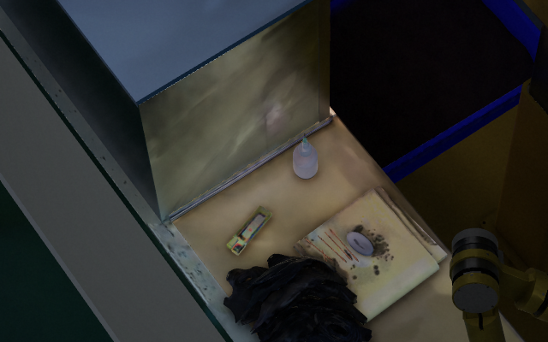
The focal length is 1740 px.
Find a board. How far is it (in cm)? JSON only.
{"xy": [390, 238], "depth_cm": 276.5}
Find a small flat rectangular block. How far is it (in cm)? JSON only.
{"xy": [259, 213], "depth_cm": 280.0}
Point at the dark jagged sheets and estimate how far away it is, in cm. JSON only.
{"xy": [265, 283], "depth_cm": 270.0}
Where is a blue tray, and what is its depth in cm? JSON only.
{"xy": [419, 150], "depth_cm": 348.2}
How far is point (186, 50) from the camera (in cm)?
248.6
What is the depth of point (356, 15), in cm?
369.7
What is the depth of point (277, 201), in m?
2.82
